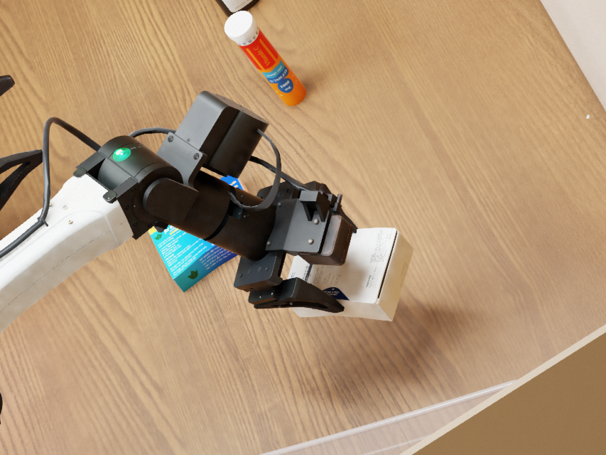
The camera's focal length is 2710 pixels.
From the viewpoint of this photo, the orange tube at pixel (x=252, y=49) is 2.8m away.
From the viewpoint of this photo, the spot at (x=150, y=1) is 3.1m away.
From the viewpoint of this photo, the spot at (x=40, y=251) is 2.4m away.
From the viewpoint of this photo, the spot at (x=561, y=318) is 2.6m away.
